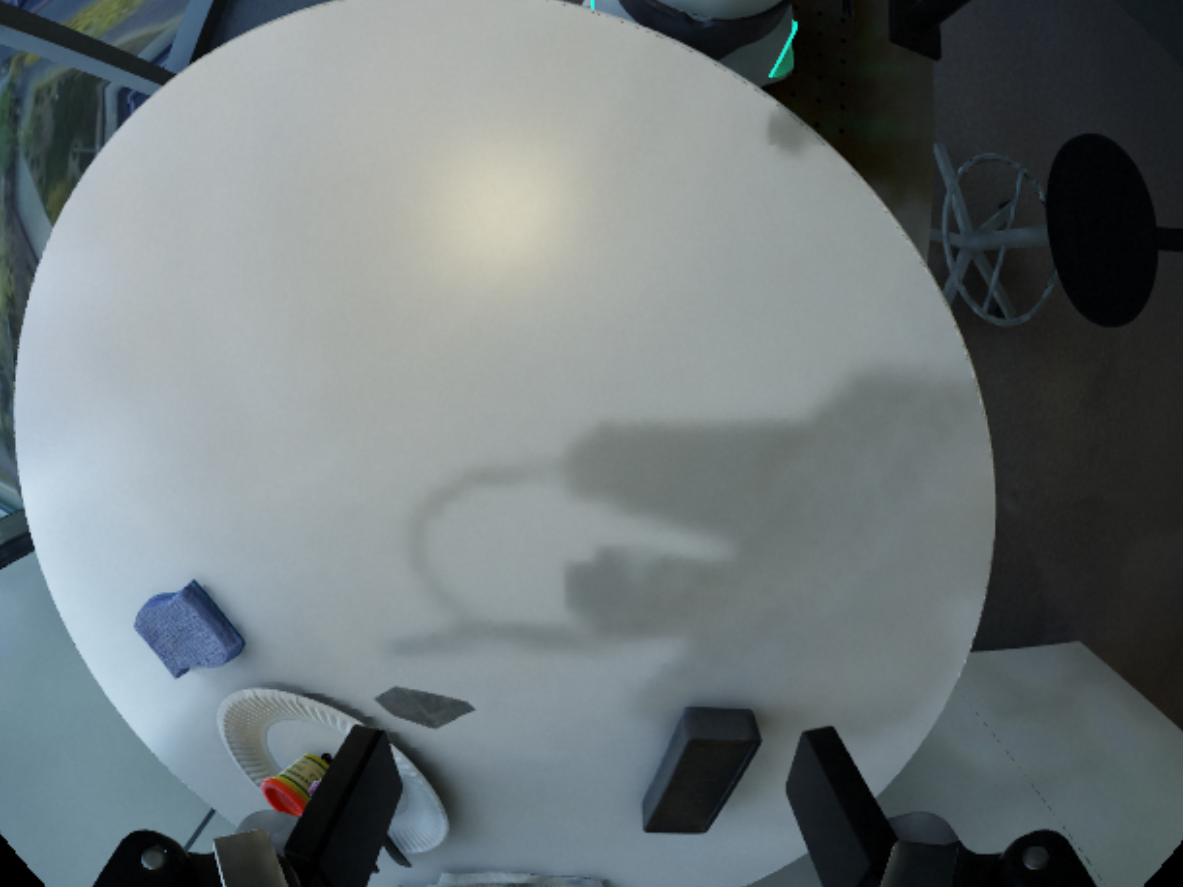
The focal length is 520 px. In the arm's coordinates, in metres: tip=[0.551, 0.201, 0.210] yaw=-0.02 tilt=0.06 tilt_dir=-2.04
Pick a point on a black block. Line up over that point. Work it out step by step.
Black block: pixel (717, 765)
Going straight down, the gripper lands at: (603, 478)
Error right in the image ~ 0.077 m
Error up in the image ~ -0.201 m
Image right, in the arm's axes = (cos(yaw), sin(yaw)) = (cos(-0.02), sin(-0.02)) = (1.000, -0.020)
Image up, in the arm's axes = (-sin(yaw), cos(yaw)) = (0.020, 1.000)
Move = error right * image right + error up * image up = 0.077 * (1.000, -0.020) + (-0.201) * (0.020, 1.000) = (0.073, -0.203) m
Target = tip + move = (0.551, 0.201) + (0.073, -0.203) = (0.624, -0.002) m
Length of the move = sqrt(0.073**2 + (-0.203)**2) = 0.216 m
Lined up already (within 0.02 m)? 0.216 >= 0.02, so no
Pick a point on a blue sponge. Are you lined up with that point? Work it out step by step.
Blue sponge: pixel (175, 632)
Going straight down, the gripper lands at: (603, 478)
Error right in the image ~ -0.337 m
Error up in the image ~ -0.153 m
Image right, in the arm's axes = (cos(yaw), sin(yaw)) = (cos(-0.02), sin(-0.02)) = (1.000, -0.020)
Image up, in the arm's axes = (-sin(yaw), cos(yaw)) = (0.020, 1.000)
Move = error right * image right + error up * image up = -0.337 * (1.000, -0.020) + (-0.153) * (0.020, 1.000) = (-0.340, -0.146) m
Target = tip + move = (0.551, 0.201) + (-0.340, -0.146) = (0.211, 0.055) m
Length of the move = sqrt((-0.340)**2 + (-0.146)**2) = 0.370 m
Lined up (within 0.02 m)? 0.370 >= 0.02, so no
